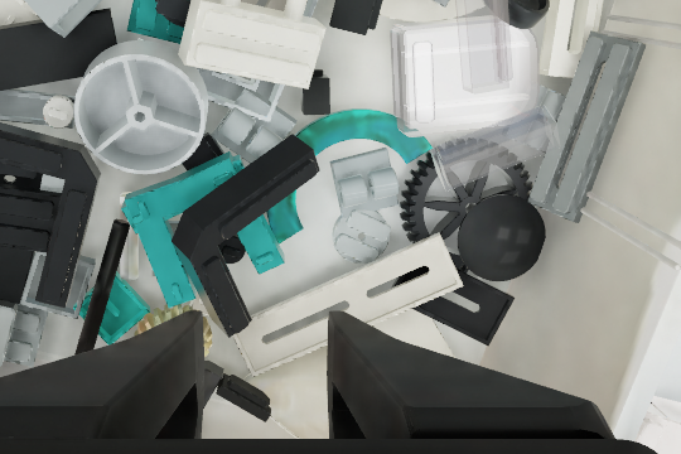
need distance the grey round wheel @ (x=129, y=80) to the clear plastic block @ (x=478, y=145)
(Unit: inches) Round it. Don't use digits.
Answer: four inches
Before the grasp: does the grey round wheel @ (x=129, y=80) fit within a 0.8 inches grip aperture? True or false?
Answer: false
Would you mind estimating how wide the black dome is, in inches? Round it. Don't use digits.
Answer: one inch
